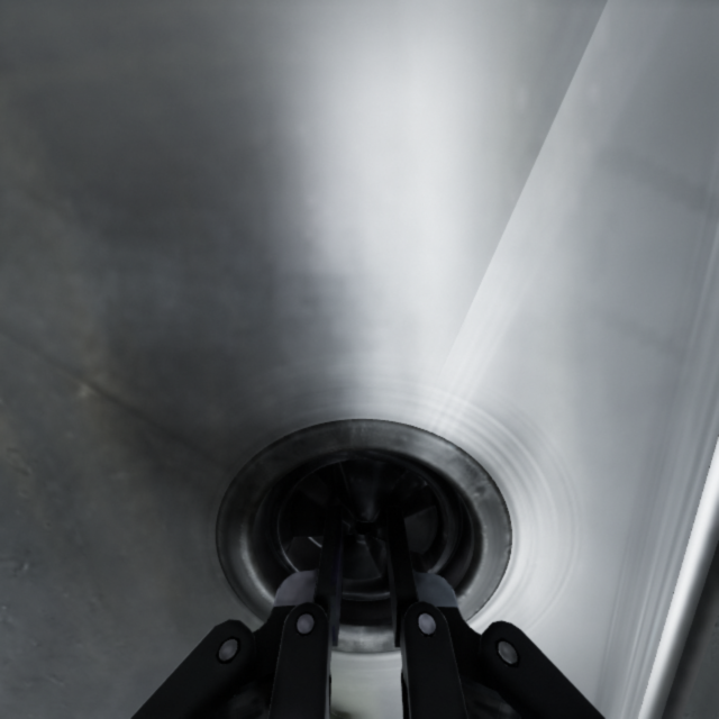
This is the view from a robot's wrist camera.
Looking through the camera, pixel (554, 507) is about 9.6 centimetres away.
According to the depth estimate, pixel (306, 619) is 7.2 centimetres from the camera.
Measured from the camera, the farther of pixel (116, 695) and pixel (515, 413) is pixel (116, 695).
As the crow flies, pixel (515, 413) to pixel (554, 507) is 4.0 centimetres.
